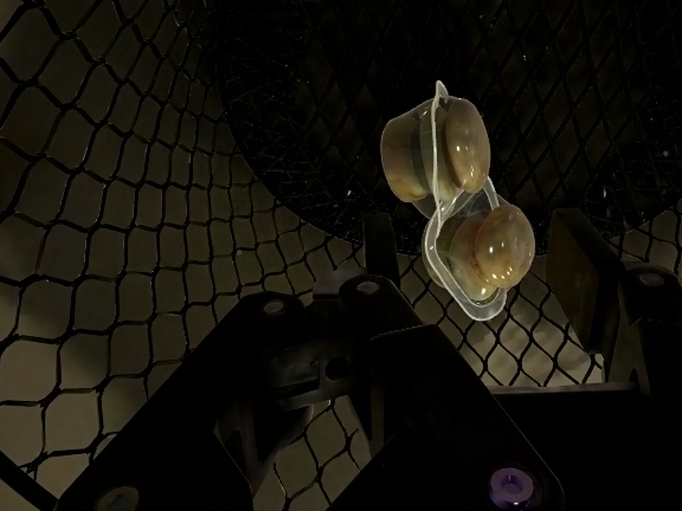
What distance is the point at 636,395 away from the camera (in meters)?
0.095

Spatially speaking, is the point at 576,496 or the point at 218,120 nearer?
the point at 576,496

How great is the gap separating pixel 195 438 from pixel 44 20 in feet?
0.459

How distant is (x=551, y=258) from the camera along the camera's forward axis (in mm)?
164

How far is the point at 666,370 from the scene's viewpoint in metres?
0.090

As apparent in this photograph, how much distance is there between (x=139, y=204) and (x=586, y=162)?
0.141 metres

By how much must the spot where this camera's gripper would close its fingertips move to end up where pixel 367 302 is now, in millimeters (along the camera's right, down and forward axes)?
(-31, 12, -52)

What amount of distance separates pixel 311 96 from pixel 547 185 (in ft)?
0.260

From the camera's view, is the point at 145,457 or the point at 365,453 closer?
the point at 145,457

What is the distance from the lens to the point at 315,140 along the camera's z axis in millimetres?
189

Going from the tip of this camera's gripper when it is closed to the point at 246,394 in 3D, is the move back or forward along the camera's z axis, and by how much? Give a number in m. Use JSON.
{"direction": "back", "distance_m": 0.067}

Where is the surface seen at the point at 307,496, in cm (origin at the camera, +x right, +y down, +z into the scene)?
(-1.5, 10.5, 26.9)

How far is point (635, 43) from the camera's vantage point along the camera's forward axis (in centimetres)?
16.5

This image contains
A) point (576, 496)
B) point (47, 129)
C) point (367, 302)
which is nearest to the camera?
point (576, 496)

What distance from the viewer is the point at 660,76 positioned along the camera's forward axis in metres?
0.170

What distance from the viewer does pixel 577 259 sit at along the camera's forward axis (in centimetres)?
14.4

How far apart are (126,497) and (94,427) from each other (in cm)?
19.1

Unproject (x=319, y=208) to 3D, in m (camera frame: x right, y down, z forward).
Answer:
(-0.007, -0.015, 0.200)

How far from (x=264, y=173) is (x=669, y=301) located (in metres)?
0.121

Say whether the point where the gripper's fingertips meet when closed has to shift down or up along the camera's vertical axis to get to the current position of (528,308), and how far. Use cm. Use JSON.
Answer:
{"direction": "down", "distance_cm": 2.2}

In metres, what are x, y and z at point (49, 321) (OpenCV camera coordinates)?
(-0.104, 0.024, 0.227)

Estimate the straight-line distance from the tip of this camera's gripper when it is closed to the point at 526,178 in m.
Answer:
0.035

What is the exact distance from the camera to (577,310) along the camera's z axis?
0.145 metres

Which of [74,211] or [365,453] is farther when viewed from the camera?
[365,453]

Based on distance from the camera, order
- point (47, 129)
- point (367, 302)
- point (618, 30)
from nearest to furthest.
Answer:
point (367, 302) → point (618, 30) → point (47, 129)

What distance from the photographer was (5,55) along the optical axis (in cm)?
18.0

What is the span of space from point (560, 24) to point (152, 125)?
121mm
